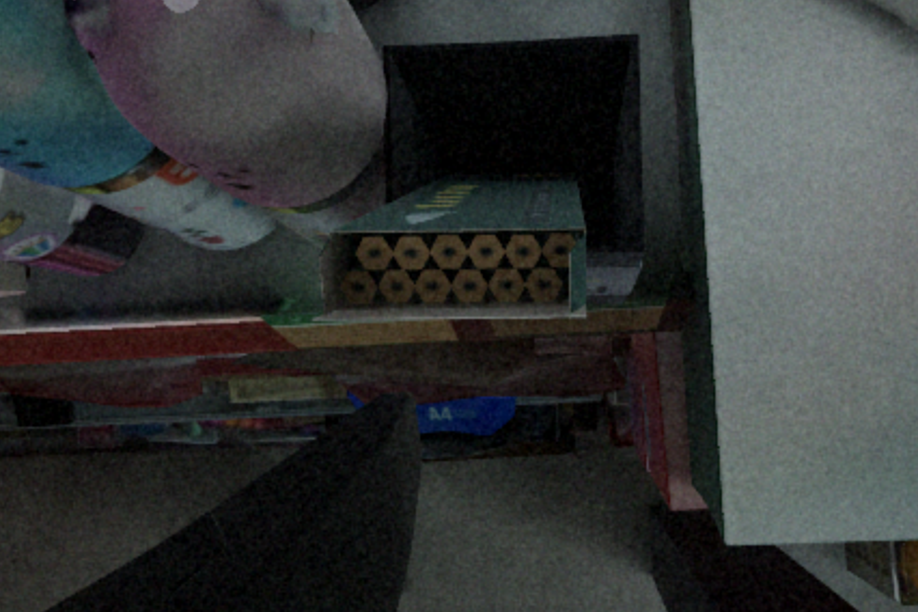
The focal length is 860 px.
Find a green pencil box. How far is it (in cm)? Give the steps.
Position in the image: (449, 263)
Opposite edges: (323, 248), (585, 244)
Apparent span = sqrt((585 - 323)^2 + (248 - 244)^2) = 262 px
Actual span: about 5.0 cm
Distance = focal length * actual span / apparent span = 860 * 5.0 / 262 = 16.4 cm
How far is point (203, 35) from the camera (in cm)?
17.6
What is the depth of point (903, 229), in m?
0.29
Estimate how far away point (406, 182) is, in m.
0.26
